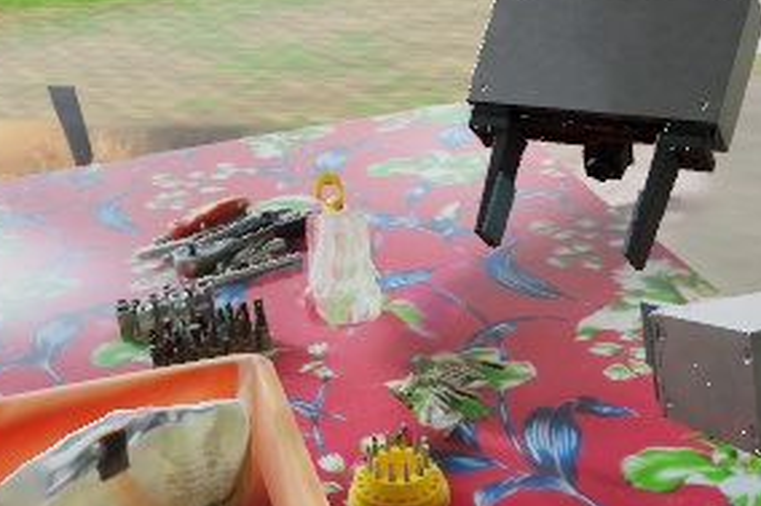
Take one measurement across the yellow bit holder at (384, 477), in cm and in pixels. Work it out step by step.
Real size ≈ 5.0 cm
Edges: (354, 480), (444, 480)
Size in the image = 444 - 354 = 90 px
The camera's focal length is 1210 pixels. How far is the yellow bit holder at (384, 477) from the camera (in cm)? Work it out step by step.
Depth = focal length · real size / size in the image = 1210 · 5.0 / 90 = 67.2 cm
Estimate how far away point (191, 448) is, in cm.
64.2
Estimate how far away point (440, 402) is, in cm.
76.1
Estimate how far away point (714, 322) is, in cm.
43.0
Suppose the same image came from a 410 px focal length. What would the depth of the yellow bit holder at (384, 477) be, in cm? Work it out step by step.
Depth = focal length · real size / size in the image = 410 · 5.0 / 90 = 22.8 cm
